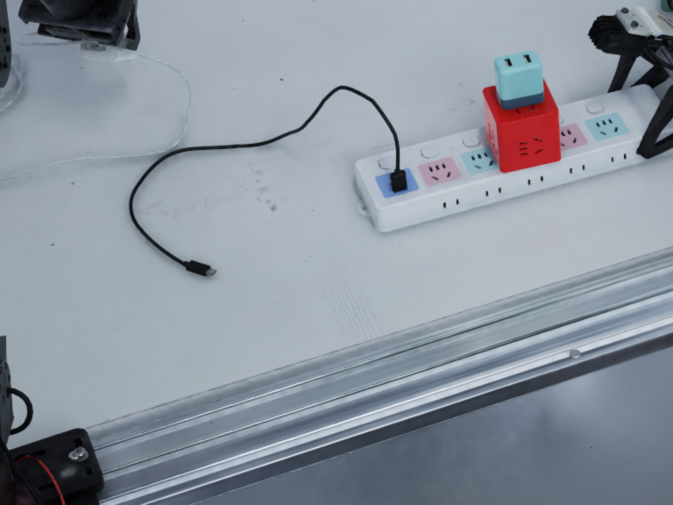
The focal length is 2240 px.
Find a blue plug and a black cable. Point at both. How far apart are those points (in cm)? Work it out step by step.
Blue plug: at (510, 85), depth ≈ 204.7 cm
Black cable: at (260, 143), depth ≈ 220.1 cm
Offset across the image ≈ 24.3 cm
Depth offset = 220.1 − 204.7 = 15.4 cm
Total distance = √(offset across the image² + depth offset²) = √(24.3² + 15.4²) = 28.8 cm
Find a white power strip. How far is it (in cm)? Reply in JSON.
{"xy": [615, 126], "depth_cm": 213.2}
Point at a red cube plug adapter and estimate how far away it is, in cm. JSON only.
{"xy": [523, 128], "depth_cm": 206.2}
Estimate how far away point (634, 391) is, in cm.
189.3
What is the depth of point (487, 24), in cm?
232.6
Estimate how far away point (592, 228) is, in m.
2.072
